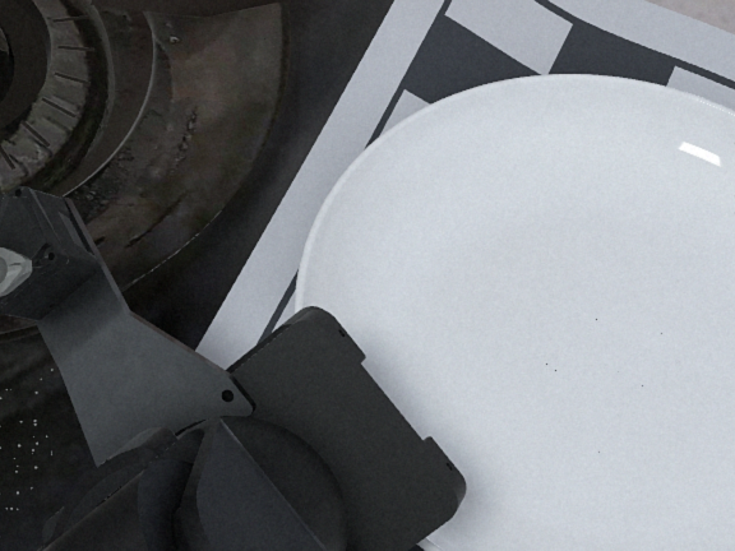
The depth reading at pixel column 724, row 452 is 0.61 meters.
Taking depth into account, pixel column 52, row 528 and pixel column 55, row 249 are 0.08 meters apart.
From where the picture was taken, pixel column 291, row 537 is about 0.41 meters away.
